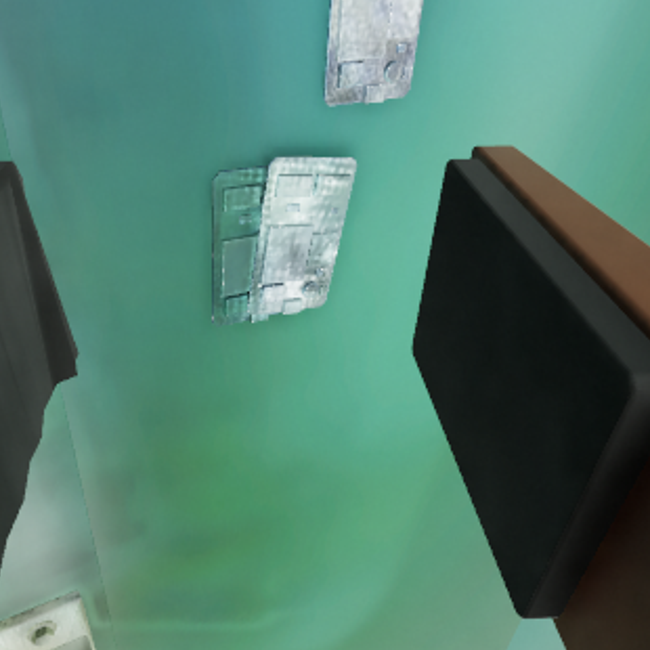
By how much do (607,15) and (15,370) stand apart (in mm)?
273

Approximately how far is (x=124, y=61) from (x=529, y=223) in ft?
0.478

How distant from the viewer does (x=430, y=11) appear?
206mm

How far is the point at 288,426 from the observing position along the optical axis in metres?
0.280

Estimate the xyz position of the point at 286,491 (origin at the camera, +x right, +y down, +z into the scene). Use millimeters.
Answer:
(-22, 86, 306)

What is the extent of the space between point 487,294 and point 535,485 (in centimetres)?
1.7

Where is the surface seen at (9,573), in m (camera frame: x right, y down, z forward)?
(-0.130, 0.102, 0.233)

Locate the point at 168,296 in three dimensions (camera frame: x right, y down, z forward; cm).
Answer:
(-5.6, -1.0, 20.7)

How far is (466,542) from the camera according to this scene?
463 millimetres

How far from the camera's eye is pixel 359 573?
1.307ft

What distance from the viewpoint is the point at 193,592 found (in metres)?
0.310

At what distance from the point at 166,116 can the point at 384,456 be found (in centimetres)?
22.6

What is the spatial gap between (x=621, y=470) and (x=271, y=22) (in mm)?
174

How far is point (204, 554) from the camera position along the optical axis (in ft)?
0.975

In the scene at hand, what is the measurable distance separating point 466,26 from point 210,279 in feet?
0.414

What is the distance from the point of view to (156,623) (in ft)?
1.005

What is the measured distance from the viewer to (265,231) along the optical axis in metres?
0.209

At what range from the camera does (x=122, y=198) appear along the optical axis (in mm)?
180
